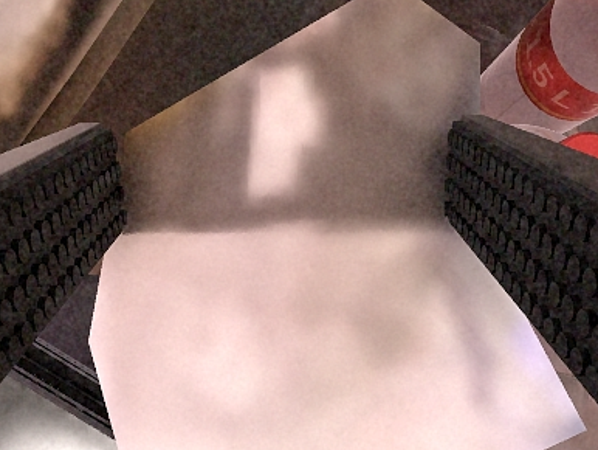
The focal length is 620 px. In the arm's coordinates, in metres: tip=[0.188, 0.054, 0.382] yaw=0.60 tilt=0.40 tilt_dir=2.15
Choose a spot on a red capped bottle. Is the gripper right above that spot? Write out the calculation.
Red capped bottle: at (595, 41)
Going straight down, the gripper lands at: (291, 262)
Gap right in the image ≈ 0.185 m
Gap up in the image ≈ 0.115 m
Image right, in the arm's axes = (cos(yaw), sin(yaw)) = (cos(0.60), sin(0.60)) = (0.825, 0.565)
Image up, in the arm's axes = (-sin(yaw), cos(yaw)) = (-0.565, 0.825)
Move = gap right · image right + gap up · image up = 0.185 · (0.825, 0.565) + 0.115 · (-0.565, 0.825) = (0.088, 0.199) m
Target = tip + move = (0.188, 0.054) + (0.088, 0.199) = (0.276, 0.253) m
Distance to move = √(0.088² + 0.199²) = 0.218 m
Lined up (within 0.02 m)? 0.218 ≥ 0.02, so no
